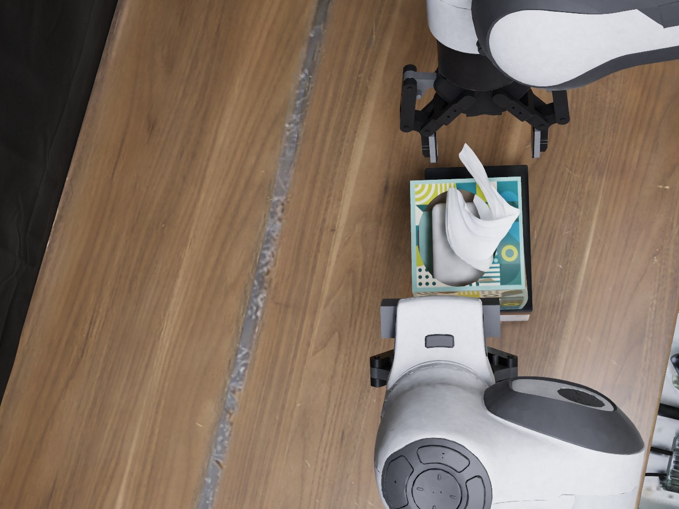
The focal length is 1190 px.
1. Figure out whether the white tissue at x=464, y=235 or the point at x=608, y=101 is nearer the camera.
The white tissue at x=464, y=235 is in front.
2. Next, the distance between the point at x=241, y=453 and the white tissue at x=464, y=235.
approx 40 cm
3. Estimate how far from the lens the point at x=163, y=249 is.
Looks like 142 cm.
